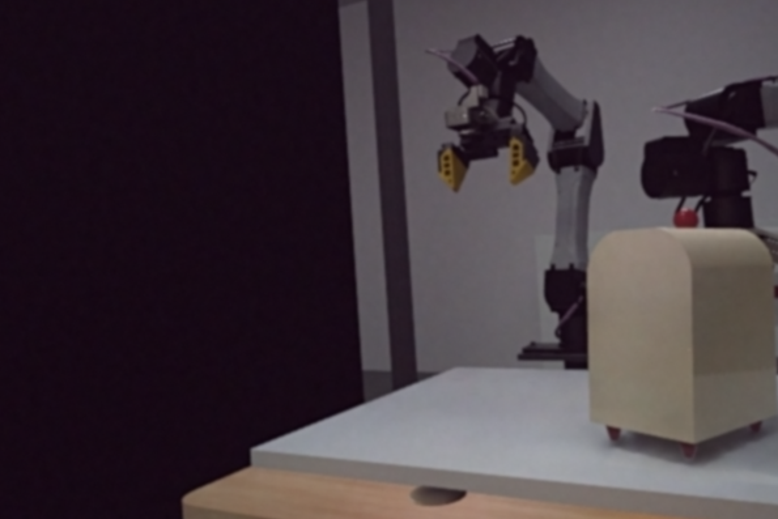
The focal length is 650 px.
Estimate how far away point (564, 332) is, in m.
1.196
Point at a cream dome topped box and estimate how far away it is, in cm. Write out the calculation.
Position in the image: (654, 302)
Edges: (648, 433), (726, 228)
Apparent size = √((726 - 648)² + (433 - 228)²) = 219 px
Real size ≈ 22.1 cm
Distance = focal length · real size / apparent size = 650 · 22.1 / 219 = 65.6 cm
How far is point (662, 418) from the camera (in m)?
0.613
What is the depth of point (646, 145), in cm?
78.1
